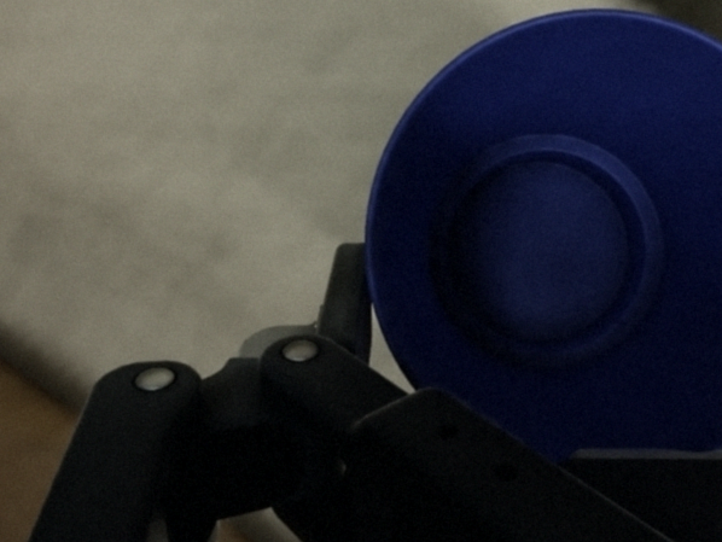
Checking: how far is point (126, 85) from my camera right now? approx. 251 mm
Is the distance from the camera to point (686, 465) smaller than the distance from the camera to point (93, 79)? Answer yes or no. yes
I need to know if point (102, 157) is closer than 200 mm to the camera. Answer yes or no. no
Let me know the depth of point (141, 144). approx. 251 mm
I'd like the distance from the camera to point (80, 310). approx. 253 mm
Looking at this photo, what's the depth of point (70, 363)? approx. 253 mm
